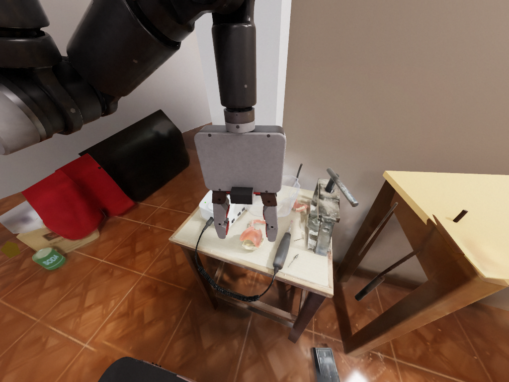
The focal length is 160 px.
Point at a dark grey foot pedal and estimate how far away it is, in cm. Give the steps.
Pixel: (324, 356)
Edge pixels: (313, 366), (335, 363)
Apparent size = √((335 - 313)² + (366 - 363)²) = 22 px
Physical size ≈ 9.5 cm
Distance from the camera = focal length · physical size / apparent size = 160 · 9.5 / 22 = 69.1 cm
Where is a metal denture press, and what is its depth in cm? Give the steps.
Pixel: (326, 214)
Edge pixels: (307, 248), (342, 183)
Apparent size = √((342 - 307)² + (248 - 183)²) = 74 px
Physical size ≈ 20.1 cm
Distance from the camera = focal length · physical size / apparent size = 160 · 20.1 / 74 = 43.5 cm
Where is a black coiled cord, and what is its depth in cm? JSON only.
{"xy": [219, 289], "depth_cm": 49.3}
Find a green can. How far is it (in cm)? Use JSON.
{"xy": [51, 261], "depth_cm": 108.5}
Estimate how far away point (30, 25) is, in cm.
14.7
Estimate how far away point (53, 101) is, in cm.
18.1
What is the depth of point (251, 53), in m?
0.194
